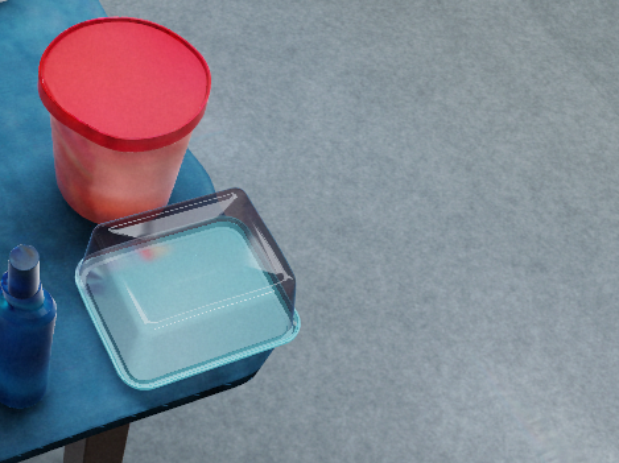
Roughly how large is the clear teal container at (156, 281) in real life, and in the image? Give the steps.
Actual span ≈ 14.1 cm
Edges: (93, 315), (282, 251)
Span in pixels = √((282 − 93)² + (315 − 251)²) = 200 px
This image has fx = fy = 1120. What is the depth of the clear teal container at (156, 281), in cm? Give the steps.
Depth = focal length × actual span / span in pixels = 1120 × 14.1 / 200 = 79.0 cm
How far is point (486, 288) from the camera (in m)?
1.857
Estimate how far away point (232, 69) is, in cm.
205.6
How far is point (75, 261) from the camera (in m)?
0.828
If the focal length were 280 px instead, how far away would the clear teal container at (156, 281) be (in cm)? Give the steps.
Depth = focal length × actual span / span in pixels = 280 × 14.1 / 200 = 19.7 cm
